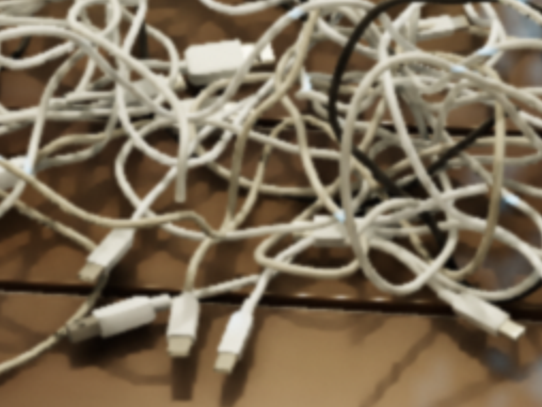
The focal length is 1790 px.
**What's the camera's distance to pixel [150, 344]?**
0.544 m.

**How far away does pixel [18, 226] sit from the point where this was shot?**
0.584 m.

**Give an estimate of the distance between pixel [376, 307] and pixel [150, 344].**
0.071 m.

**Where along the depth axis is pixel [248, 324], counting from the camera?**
0.532 m.

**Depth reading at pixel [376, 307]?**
0.554 m.

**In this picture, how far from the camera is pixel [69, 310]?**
0.556 m.

